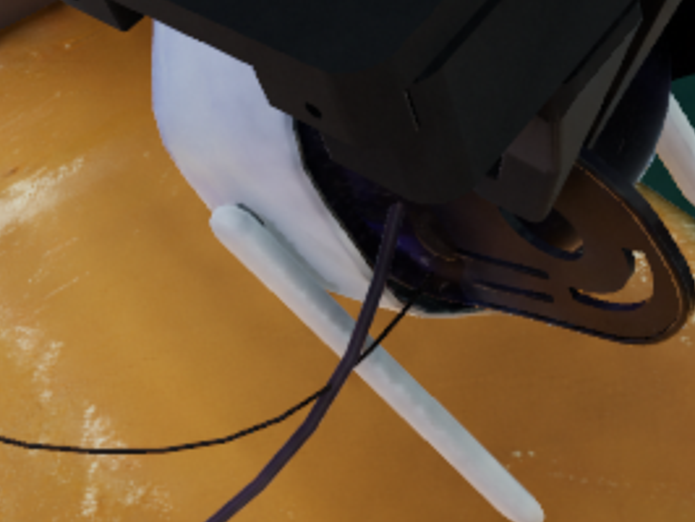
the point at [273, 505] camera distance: 16 inches.
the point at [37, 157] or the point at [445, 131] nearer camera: The point at [445, 131].
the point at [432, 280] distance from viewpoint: 11 inches.
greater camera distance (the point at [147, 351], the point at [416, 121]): The point at [147, 351].
